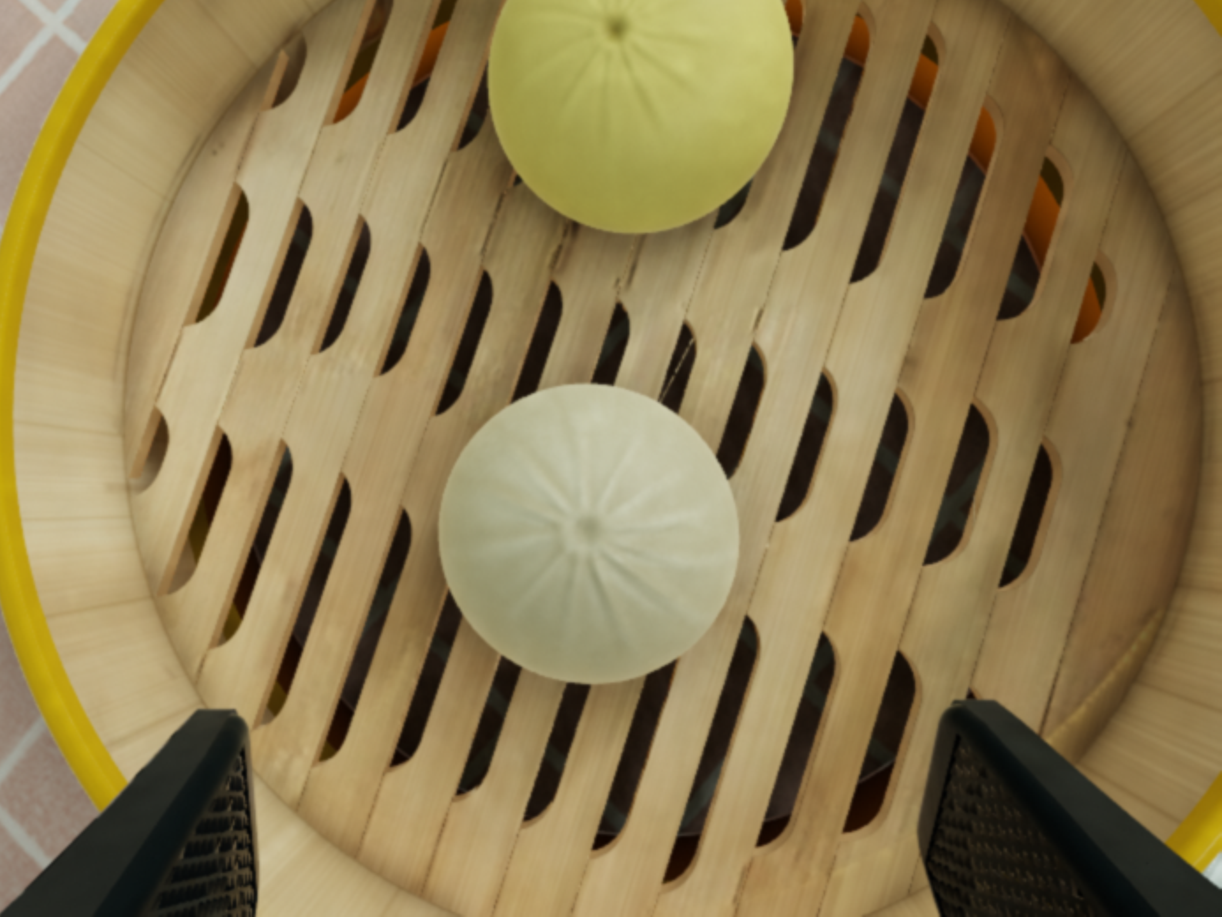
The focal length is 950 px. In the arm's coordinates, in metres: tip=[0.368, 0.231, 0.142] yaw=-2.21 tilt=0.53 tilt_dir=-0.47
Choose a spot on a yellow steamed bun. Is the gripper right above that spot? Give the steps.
Yellow steamed bun: at (633, 44)
Spot straight below the gripper: (612, 672)
Error right in the picture ≈ 0.004 m
Error up in the picture ≈ 0.102 m
Picture right, in the arm's axes = (cos(yaw), sin(yaw)) = (cos(-2.21), sin(-2.21)) = (-0.597, -0.803)
Picture up, in the arm's axes = (-sin(yaw), cos(yaw)) = (0.803, -0.597)
Move = error right × picture right + error up × picture up = 0.004 × (-0.597, -0.803) + 0.102 × (0.803, -0.597) = (0.080, -0.064) m
New position = tip + move = (0.368, 0.231) + (0.080, -0.064) = (0.448, 0.167) m
Length of the move = √(0.080² + (-0.064)²) = 0.102 m
Lined up (within 0.02 m)? 0.102 ≥ 0.02, so no
